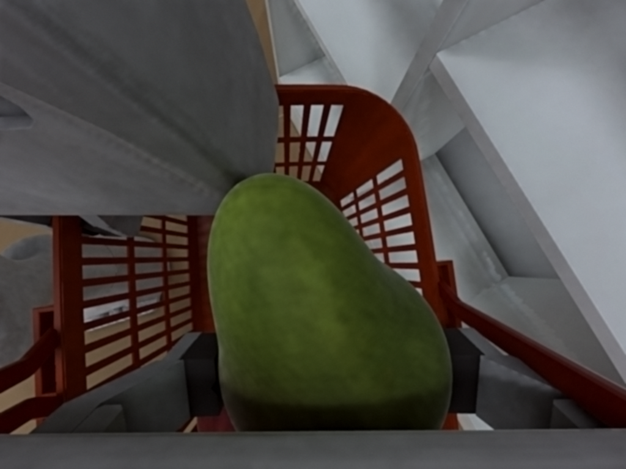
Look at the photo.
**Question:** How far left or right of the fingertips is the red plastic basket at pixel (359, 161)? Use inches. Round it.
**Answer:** For the red plastic basket at pixel (359, 161): 1 inch right.

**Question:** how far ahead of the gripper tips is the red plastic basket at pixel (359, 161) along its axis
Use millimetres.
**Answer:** Roughly 97 millimetres.

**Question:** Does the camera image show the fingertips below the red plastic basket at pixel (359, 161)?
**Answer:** Yes.

